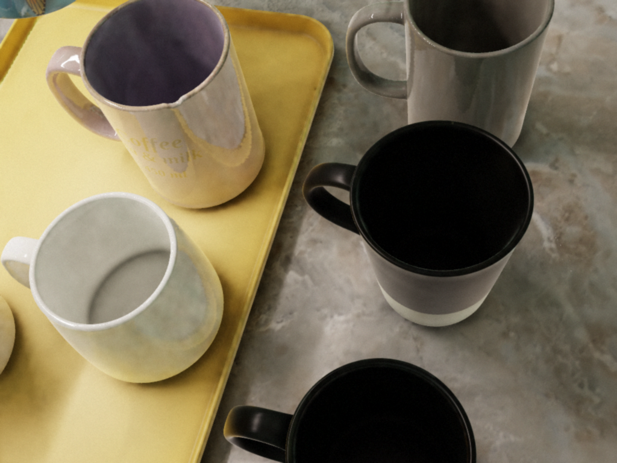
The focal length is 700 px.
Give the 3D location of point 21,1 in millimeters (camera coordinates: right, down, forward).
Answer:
(-162, -129, 393)

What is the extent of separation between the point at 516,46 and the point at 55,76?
0.274 meters

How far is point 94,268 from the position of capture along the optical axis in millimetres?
440

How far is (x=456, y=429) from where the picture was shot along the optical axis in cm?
31.9

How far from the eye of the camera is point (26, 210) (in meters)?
0.495

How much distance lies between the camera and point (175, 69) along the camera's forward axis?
46.5 cm

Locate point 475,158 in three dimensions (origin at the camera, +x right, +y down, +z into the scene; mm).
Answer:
(89, -39, 374)

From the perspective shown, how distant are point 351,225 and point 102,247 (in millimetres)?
156

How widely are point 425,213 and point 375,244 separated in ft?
0.338

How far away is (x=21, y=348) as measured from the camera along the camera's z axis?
44.7cm

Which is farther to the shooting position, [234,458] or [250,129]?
[250,129]

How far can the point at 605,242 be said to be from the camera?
0.431 meters

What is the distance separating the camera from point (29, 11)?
399mm

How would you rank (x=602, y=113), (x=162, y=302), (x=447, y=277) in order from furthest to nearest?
(x=602, y=113)
(x=162, y=302)
(x=447, y=277)

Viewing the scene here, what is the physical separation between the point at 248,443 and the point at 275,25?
319mm

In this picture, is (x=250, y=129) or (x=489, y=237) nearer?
(x=489, y=237)

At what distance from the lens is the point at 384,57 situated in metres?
0.519
